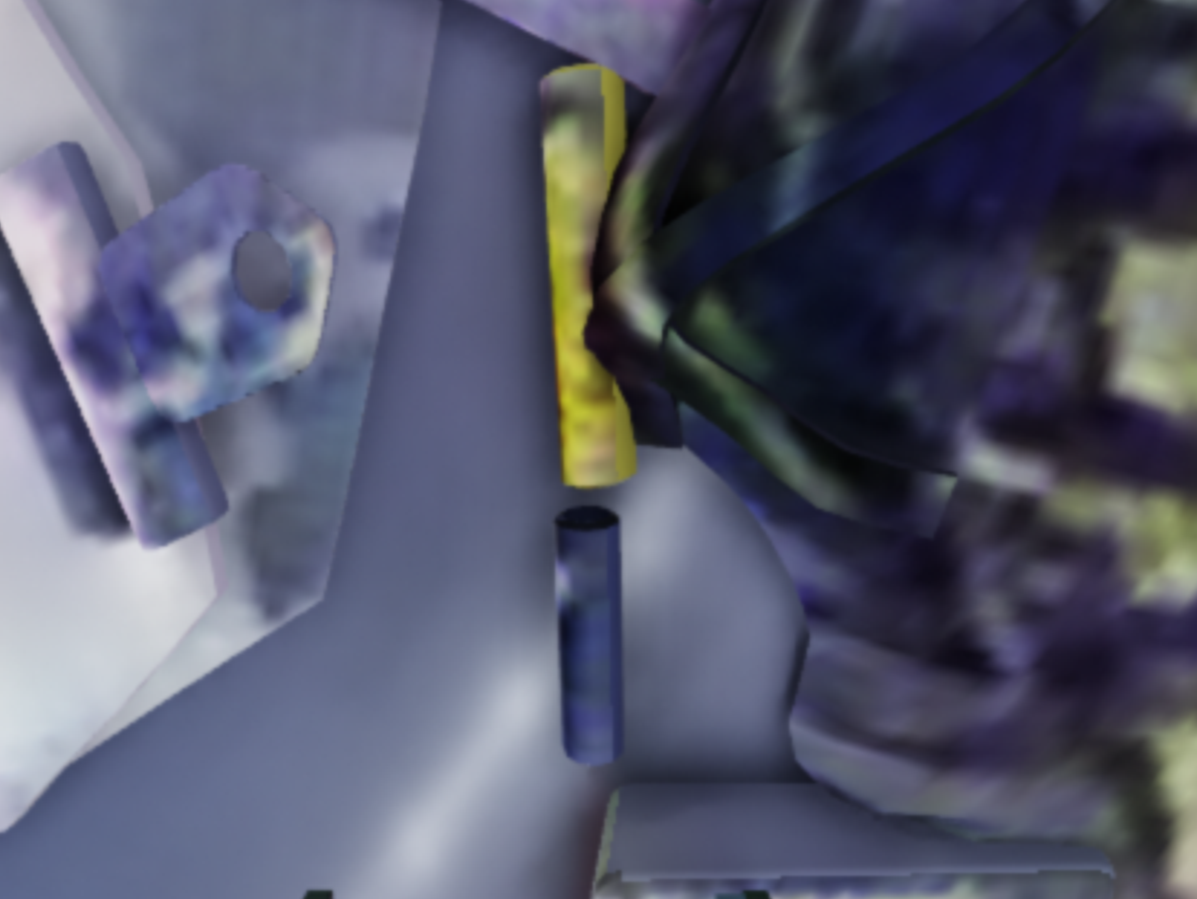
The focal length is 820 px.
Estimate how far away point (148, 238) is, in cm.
13.0
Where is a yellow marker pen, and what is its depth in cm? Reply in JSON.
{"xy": [588, 151], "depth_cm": 13.4}
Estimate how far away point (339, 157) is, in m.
0.142
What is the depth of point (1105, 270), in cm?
12.8
